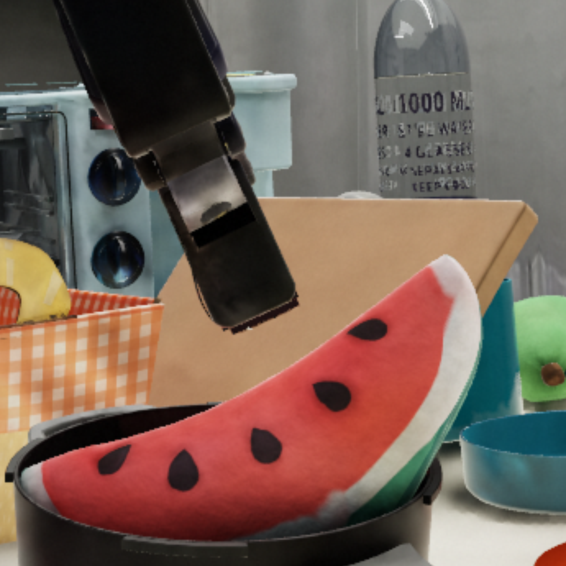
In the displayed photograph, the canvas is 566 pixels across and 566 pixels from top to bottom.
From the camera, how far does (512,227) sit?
2.742 feet

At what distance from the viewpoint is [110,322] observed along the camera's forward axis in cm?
77.4

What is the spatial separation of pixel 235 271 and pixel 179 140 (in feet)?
0.122

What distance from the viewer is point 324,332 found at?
87.9cm

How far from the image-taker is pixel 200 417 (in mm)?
464

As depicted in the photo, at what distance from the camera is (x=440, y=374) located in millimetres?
451

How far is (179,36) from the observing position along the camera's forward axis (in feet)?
1.319

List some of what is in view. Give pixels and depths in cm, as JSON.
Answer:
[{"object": "clear water bottle", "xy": [417, 122], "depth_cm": 127.5}]

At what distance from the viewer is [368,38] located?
2.202 meters

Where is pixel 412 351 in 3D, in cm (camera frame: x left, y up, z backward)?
(-3.3, -1.8, -45.3)

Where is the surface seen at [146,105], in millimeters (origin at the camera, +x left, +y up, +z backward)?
(31, 41, -402)

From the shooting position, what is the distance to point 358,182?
7.336 feet
